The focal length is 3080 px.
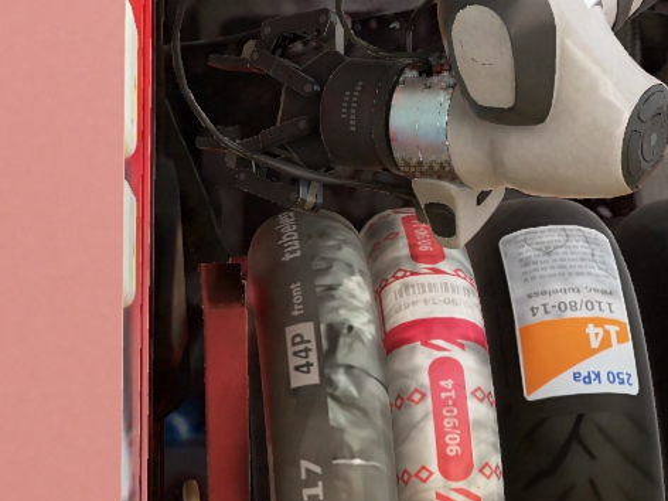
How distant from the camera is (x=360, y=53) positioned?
3322mm

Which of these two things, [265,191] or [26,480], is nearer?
[26,480]

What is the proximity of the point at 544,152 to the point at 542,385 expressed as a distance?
16.78 inches

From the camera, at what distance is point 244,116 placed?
10.886 feet

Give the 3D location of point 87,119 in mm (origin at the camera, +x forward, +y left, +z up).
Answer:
(1605, 129, 68)

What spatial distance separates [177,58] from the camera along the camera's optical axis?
80.81 inches

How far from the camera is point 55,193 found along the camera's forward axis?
63.08 inches

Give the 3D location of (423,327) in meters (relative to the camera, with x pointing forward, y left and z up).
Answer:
(2.369, -0.069, -0.059)

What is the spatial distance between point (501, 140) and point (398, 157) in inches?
3.41

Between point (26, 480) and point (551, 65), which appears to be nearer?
point (26, 480)

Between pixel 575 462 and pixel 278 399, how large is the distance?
9.04 inches

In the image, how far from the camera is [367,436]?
2317 mm

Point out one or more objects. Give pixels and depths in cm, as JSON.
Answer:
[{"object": "red tire rack", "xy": [222, 297], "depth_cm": 237.2}]

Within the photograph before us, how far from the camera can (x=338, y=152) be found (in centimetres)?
206.4

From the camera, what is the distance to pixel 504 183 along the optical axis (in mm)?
2000

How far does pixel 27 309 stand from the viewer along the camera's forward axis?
1598mm

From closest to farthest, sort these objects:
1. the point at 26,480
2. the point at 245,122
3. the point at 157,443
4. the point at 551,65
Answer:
1. the point at 26,480
2. the point at 551,65
3. the point at 157,443
4. the point at 245,122

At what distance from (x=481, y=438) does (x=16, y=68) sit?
31.93 inches
